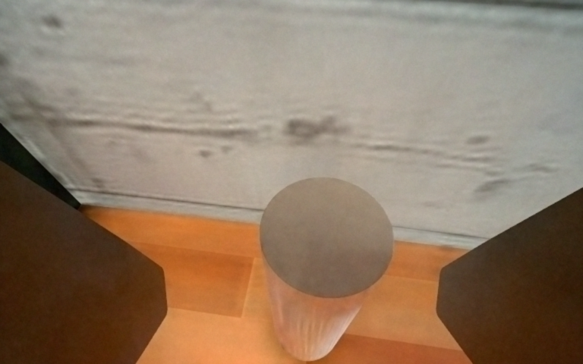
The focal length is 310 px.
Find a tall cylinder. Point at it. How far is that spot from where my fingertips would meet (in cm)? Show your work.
Where the fingertips would meet: pixel (301, 288), depth ~ 7.1 cm
Tall cylinder: pixel (343, 265), depth ~ 6.2 cm
Ahead = object depth - fingertip depth = 6.2 - 7.1 = -0.9 cm
Right of the fingertips ~ 0.8 cm
Down from the fingertips ~ -0.8 cm
Total distance = sqrt(ahead**2 + right**2 + down**2) = sqrt((-0.9)**2 + 0.8**2 + (-0.8)**2) = 1.4 cm
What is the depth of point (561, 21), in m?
0.072
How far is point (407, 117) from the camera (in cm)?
10.0
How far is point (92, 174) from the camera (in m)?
0.151
